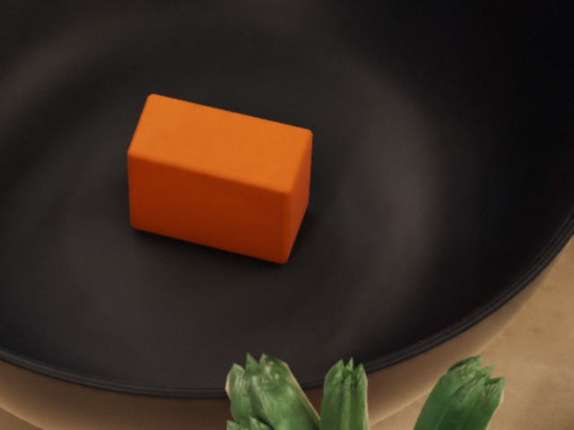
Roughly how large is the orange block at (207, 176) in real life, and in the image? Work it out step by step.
Physical span ~ 4.3 cm
Edges: (127, 158), (308, 199)
Span in pixels = sqrt((308 - 127)**2 + (199 - 158)**2) = 186 px
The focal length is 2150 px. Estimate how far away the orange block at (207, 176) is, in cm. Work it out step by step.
Depth = focal length * physical span / span in pixels = 2150 * 4.3 / 186 = 49.7 cm
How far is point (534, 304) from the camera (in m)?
0.478
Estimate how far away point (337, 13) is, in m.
0.510
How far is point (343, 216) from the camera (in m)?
0.488
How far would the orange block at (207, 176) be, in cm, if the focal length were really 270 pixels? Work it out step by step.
Depth = focal length * physical span / span in pixels = 270 * 4.3 / 186 = 6.2 cm
